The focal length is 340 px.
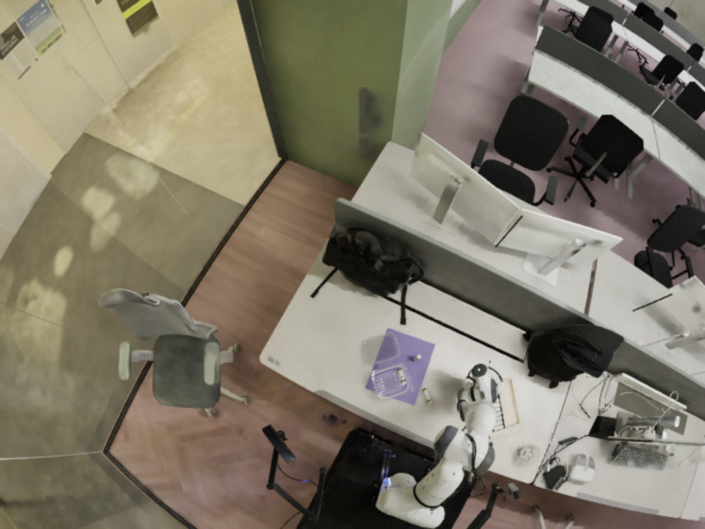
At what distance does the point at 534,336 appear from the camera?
1.515 m

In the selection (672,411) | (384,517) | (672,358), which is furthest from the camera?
(672,358)

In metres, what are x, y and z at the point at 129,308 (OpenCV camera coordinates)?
(-1.208, 0.237, 1.537)

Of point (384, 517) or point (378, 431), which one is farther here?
point (378, 431)

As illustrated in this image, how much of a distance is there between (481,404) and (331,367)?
2.560ft

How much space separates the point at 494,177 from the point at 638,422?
1967mm

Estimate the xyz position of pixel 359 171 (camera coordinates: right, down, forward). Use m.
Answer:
(0.055, -0.745, 2.613)

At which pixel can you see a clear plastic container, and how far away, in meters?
(384,347), 1.609 meters

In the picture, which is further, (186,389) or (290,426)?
(290,426)

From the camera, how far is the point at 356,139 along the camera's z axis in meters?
2.282

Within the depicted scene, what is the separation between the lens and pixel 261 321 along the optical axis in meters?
2.406

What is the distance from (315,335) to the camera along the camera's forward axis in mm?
1657

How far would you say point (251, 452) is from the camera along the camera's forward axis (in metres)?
2.044

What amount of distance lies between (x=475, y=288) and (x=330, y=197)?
1618 mm

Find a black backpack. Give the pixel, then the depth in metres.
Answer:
(352, 253), 1.489 metres

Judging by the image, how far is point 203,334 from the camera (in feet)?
5.729

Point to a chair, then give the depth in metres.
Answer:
[186, 358], 1.872 metres

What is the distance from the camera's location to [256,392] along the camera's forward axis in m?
2.210

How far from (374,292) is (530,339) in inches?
35.51

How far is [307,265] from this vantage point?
2.572 meters

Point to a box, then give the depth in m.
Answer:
(508, 407), 1.500 m
